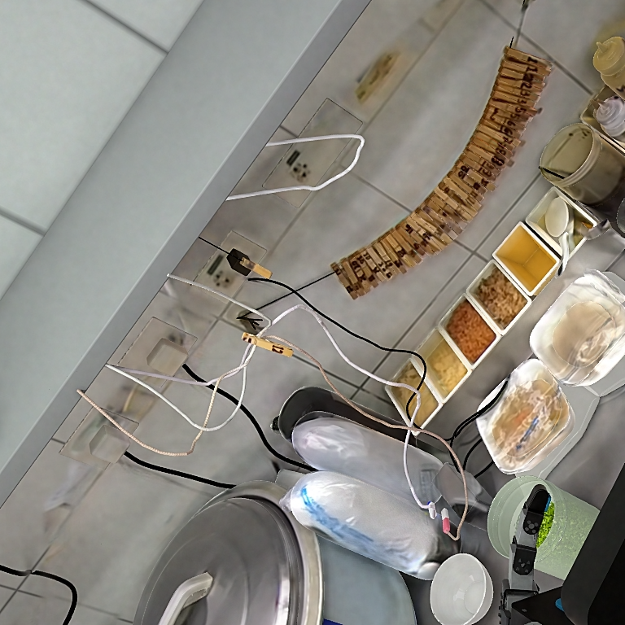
Of the surface at 32,24 and the surface at 390,486, the one with the larger depth is the surface at 390,486.
The segment joining the surface at 295,574 and the surface at 159,618 has a length of 0.9 ft.
From where the picture was taken, the surface at 417,366 is about 5.7 ft away.
Comparing the surface at 295,574 and the surface at 55,326, the smaller distance from the camera belongs to the surface at 55,326.
The actual distance between the surface at 32,24 and the surface at 275,8 is close to 1.1 ft.
Of the surface at 159,618 and the surface at 275,8, the more distant from the viewpoint is the surface at 159,618.
